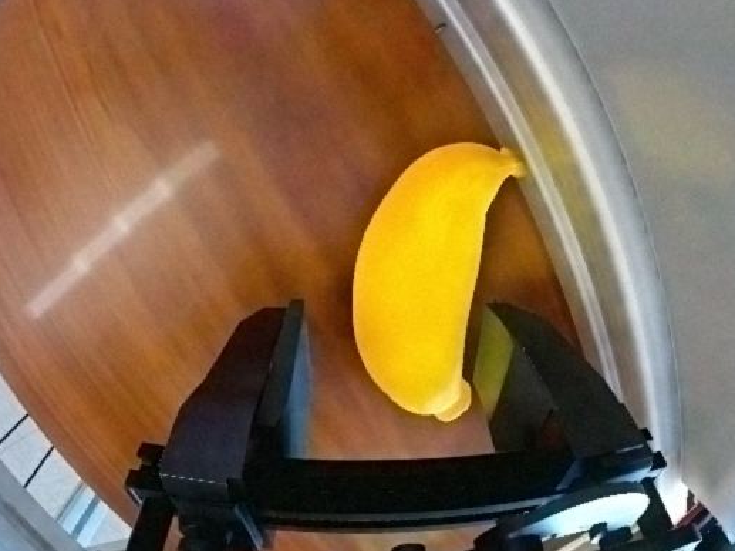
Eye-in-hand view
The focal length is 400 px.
How far in the gripper's pointing direction does point x=84, y=298 lie beyond the fingertips, in millimetres?
approximately 14mm
How far in the gripper's pointing direction does point x=95, y=188 lie beyond the fingertips, in millimetres?
approximately 23mm
How far in the gripper's pointing direction does point x=421, y=83 lie beyond the fingertips, in millimetres?
approximately 35mm
Please give the horizontal and the vertical move that line up the jaws with point x=95, y=188. [millimetres]
89mm left, 35mm up
how far left or right do the fingers have to go to be in line with point x=84, y=298
[millimetres]
99mm left
